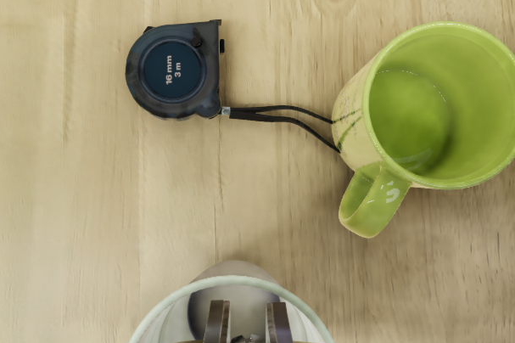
<question>I need to know whether the green cup at (395, 107) is less than 40 cm from the hand's fingertips.</question>
<answer>Yes</answer>
<question>What's the spacing between the jaw tips and the tape measure at (190, 89)?</question>
<answer>Roughly 17.0 cm</answer>
